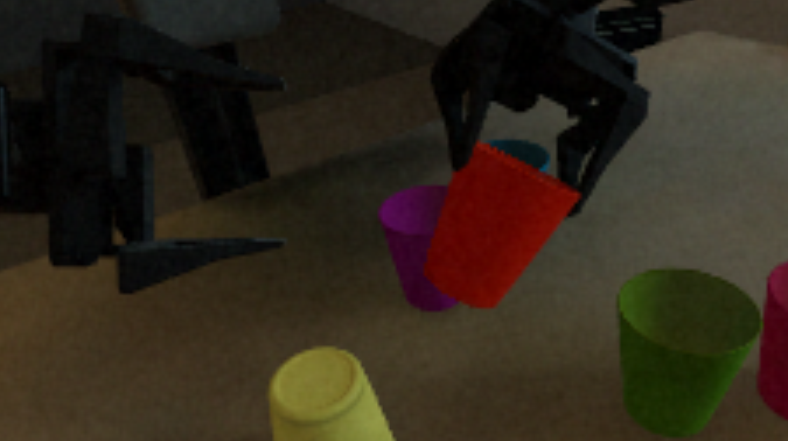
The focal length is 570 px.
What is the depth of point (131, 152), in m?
0.302
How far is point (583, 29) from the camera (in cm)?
34.2
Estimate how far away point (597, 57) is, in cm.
34.3
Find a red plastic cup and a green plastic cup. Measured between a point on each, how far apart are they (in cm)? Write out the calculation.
Red plastic cup: pixel (488, 246), depth ≈ 32.6 cm
Green plastic cup: pixel (698, 316), depth ≈ 37.1 cm
Difference in the image plane ≈ 14.8 cm
Depth difference = 37.1 - 32.6 = 4.5 cm
Total distance = sqrt(difference in the image plane^2 + depth difference^2) = sqrt(14.8^2 + 4.5^2) = 15.5 cm
